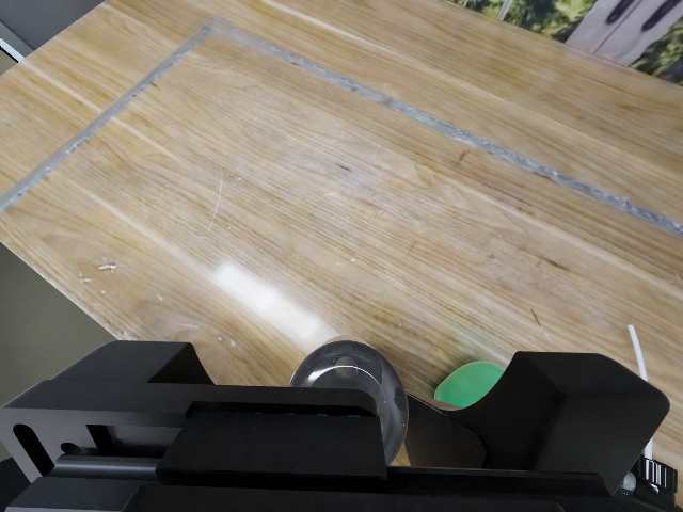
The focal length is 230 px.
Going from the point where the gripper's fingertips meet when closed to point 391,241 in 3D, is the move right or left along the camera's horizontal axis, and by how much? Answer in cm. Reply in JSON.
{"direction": "right", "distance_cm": 6.2}

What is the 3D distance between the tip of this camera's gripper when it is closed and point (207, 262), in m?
0.23

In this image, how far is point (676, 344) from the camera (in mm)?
250

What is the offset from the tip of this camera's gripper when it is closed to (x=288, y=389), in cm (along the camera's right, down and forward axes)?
(-1.0, -6.4, -10.6)

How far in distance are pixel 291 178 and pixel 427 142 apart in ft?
0.67

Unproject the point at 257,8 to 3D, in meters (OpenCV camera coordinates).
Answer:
(-0.154, -0.455, 0.413)

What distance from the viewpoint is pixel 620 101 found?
1.128 ft

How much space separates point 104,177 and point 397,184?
0.41 meters

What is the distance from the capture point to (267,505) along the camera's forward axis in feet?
0.08

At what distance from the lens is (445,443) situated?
7.7 cm

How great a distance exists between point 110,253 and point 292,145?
0.28 meters

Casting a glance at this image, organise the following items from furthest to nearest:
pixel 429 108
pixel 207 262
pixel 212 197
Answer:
pixel 429 108
pixel 212 197
pixel 207 262

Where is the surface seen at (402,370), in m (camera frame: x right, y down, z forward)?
(0.067, 0.125, 0.246)

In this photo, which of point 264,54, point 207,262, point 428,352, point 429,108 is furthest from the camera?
point 264,54

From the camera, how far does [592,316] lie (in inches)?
10.20

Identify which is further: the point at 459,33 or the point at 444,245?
the point at 459,33

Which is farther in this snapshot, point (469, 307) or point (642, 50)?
point (642, 50)

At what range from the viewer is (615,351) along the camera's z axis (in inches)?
9.79

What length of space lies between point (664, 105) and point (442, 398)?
0.55 metres

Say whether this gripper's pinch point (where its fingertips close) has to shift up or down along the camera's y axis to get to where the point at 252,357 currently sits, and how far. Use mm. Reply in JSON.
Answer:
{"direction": "down", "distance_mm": 28}

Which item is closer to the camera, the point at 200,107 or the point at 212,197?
the point at 212,197

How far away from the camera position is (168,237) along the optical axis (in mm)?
292

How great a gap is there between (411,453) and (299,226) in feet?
0.80

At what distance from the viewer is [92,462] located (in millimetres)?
34

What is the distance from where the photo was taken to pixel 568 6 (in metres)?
0.35

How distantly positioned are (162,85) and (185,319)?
378 millimetres

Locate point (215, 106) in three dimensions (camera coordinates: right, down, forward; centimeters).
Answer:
(-19.7, -23.3, 35.1)
